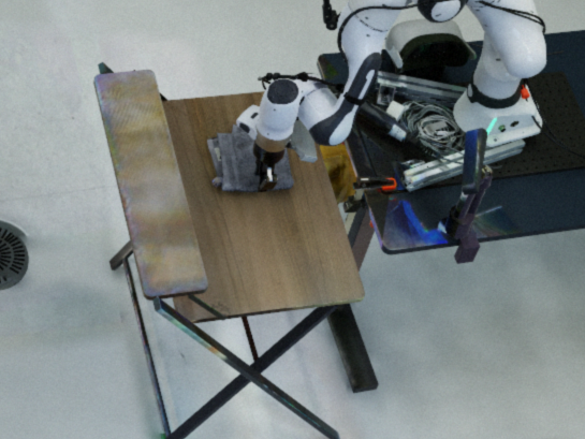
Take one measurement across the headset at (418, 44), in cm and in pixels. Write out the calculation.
Physical size ~ 19.7 cm
Endpoints: (385, 49), (464, 39)
Size in pixels = sqrt((464 - 385)**2 + (49 - 39)**2) = 80 px
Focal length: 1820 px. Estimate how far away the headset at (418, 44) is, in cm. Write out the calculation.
Depth = focal length * physical size / size in pixels = 1820 * 19.7 / 80 = 448.2 cm
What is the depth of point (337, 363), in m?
5.00
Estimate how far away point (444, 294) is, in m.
5.19
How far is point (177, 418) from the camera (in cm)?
481.0
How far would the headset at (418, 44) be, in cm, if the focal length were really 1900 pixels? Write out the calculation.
Depth = focal length * physical size / size in pixels = 1900 * 19.7 / 80 = 467.9 cm
